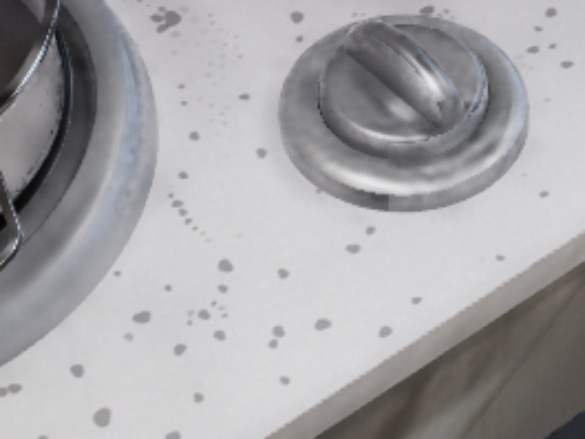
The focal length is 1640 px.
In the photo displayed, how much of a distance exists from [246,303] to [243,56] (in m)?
0.068

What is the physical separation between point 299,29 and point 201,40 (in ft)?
0.072

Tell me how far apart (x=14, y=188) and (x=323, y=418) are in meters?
0.073

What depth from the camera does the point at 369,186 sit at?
0.334 m

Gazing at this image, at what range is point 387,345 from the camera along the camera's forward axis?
0.316 metres

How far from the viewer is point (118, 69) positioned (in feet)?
1.146

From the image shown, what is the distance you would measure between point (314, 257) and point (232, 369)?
0.031 metres

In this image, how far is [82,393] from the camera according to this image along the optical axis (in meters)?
0.313

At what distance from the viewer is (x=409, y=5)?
373 mm

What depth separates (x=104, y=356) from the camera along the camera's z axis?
1.044 ft

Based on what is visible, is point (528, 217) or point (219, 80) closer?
point (528, 217)

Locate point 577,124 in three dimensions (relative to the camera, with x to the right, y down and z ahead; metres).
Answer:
(0.061, -0.020, 0.348)

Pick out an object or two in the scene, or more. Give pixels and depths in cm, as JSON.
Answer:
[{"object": "dial", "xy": [418, 78], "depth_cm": 33.3}]

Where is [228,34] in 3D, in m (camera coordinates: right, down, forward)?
(-0.014, -0.042, 0.371)

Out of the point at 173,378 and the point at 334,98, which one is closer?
the point at 173,378

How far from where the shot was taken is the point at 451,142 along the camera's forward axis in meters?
0.337

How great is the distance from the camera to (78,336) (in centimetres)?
32.1
